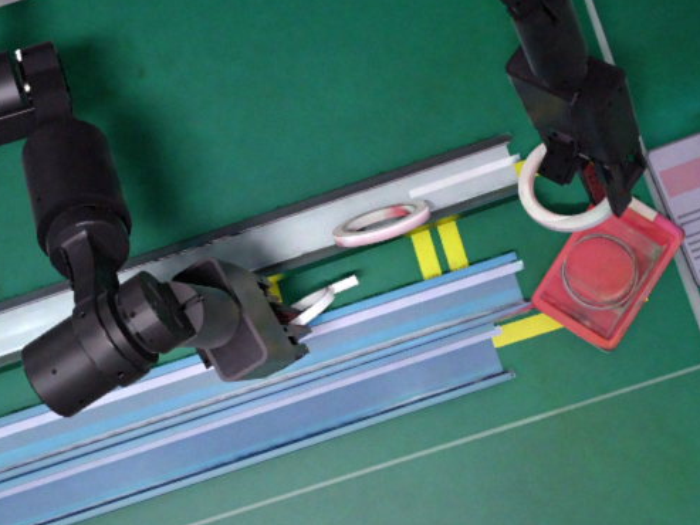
Depth to the red plastic basket at pixel 651,231, please. [cm] Number only.
150
depth from camera for the white tape roll at pixel 534,156
[cm] Number only.
140
Depth ordering question: the point at 347,190 in front of the point at 46,139 relative to the camera?
no
In terms of distance from the camera, does the point at 247,365 exceed the point at 53,493?
no
